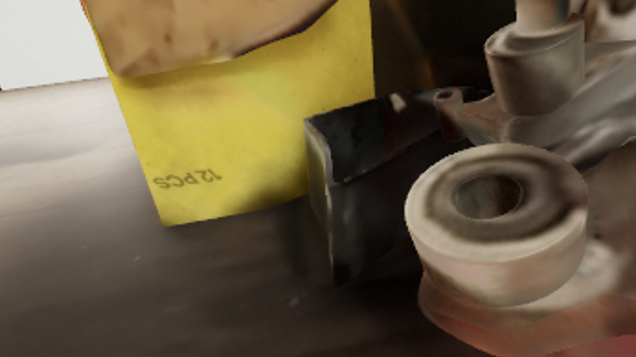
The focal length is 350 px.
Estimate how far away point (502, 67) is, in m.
0.115
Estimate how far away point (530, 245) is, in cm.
7.0
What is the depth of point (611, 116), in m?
0.100
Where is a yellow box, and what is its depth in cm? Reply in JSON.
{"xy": [249, 67], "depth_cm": 21.0}
